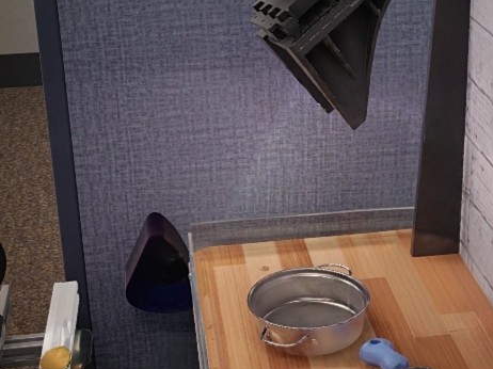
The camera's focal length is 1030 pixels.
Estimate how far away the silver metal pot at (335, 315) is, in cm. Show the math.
Physical size ≈ 9.1 cm
Edge pixels: (254, 318), (369, 302)
Apparent size = sqrt((369 - 254)^2 + (318 - 302)^2) = 116 px
Depth = focal length * physical size / apparent size = 1030 * 9.1 / 116 = 80.8 cm
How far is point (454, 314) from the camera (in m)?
0.84
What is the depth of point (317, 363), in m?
0.78
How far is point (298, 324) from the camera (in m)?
0.82
